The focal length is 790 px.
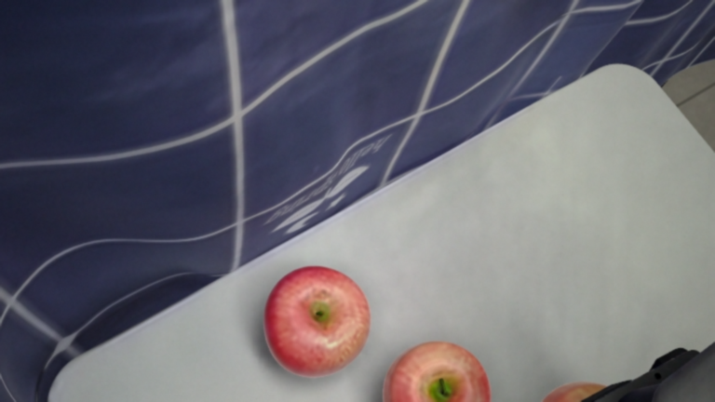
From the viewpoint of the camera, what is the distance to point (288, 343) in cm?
55.6

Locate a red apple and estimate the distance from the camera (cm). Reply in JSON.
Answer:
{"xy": [303, 332], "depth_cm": 55.6}

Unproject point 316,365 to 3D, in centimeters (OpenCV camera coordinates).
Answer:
(-2.9, 11.6, 55.9)

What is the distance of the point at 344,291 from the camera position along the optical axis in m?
0.571

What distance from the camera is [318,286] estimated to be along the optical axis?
1.874ft

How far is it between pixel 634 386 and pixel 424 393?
0.154 metres

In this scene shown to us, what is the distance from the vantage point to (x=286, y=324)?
1.831ft

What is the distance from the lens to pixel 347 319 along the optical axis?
0.564m

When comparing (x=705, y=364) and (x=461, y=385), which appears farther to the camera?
(x=461, y=385)

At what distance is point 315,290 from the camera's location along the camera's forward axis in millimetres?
570

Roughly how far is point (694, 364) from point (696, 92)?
1397 millimetres

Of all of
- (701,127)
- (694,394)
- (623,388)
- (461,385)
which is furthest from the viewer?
(701,127)

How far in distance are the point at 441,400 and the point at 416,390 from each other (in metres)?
0.021

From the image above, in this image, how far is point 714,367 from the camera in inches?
14.25

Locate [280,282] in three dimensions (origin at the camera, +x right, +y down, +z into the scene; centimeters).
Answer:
(-5.6, 6.0, 57.8)

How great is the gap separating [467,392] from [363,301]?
0.097 m

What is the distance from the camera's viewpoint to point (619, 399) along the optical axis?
0.437 meters

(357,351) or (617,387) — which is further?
(357,351)
